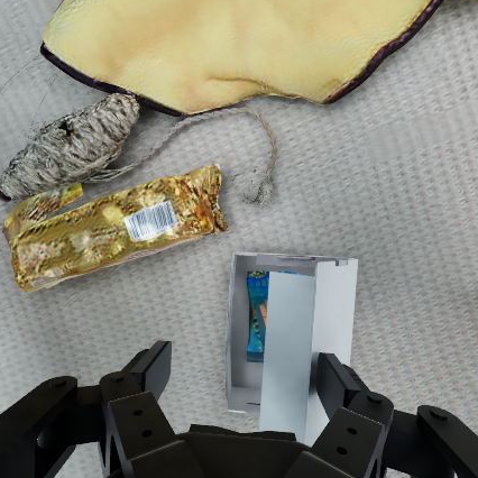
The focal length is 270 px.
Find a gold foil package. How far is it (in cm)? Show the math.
Position in the image: (131, 218)
Edge pixels: (10, 251), (221, 184)
Apparent span = sqrt((221 - 10)^2 + (251 - 184)^2) = 221 px
Actual span ≈ 17.6 cm
Distance from the camera = focal length * actual span / apparent span = 270 * 17.6 / 221 = 21.5 cm
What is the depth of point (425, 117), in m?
0.237
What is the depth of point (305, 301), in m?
0.135
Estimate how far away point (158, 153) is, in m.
0.253
